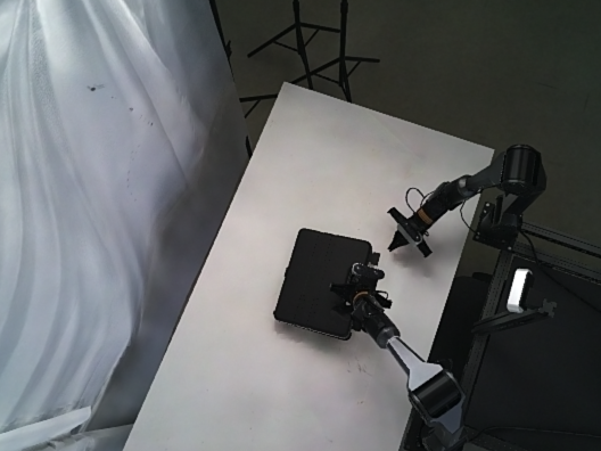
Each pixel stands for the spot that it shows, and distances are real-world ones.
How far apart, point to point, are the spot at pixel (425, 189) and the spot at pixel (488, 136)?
Around 100 centimetres.
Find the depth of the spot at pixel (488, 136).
Around 250 centimetres.
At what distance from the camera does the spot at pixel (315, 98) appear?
Around 177 centimetres.
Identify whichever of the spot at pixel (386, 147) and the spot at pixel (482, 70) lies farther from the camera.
The spot at pixel (482, 70).
